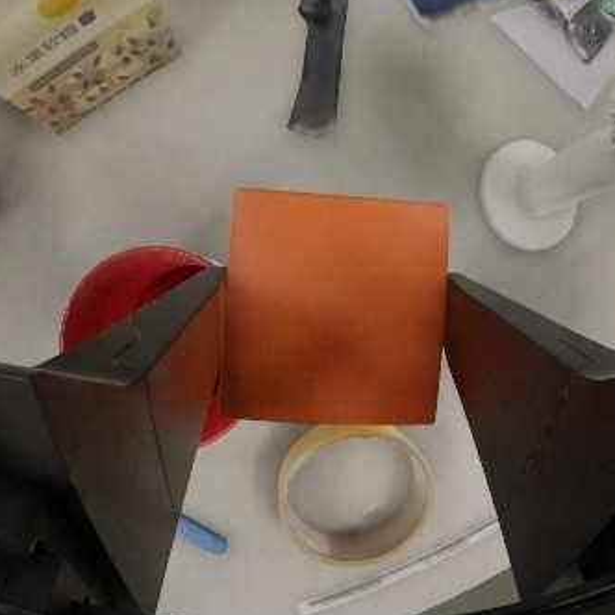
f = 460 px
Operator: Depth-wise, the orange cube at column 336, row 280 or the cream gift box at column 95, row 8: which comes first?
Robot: the orange cube
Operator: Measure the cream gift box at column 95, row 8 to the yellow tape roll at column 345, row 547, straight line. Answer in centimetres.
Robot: ~32.3 centimetres
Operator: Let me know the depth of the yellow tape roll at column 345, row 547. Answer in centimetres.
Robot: ~26.0 centimetres
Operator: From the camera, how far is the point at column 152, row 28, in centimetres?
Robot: ~20.7 centimetres
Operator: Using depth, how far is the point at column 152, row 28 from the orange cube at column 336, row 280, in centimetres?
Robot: ~20.0 centimetres
